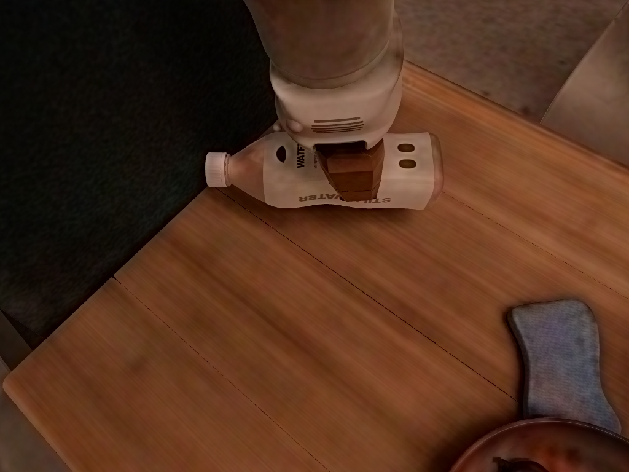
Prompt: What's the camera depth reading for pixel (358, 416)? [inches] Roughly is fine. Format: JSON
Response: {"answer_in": 17}

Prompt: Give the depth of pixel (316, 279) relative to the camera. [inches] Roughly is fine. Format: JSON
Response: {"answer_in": 20}

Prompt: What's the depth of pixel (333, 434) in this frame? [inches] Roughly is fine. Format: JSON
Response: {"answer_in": 17}

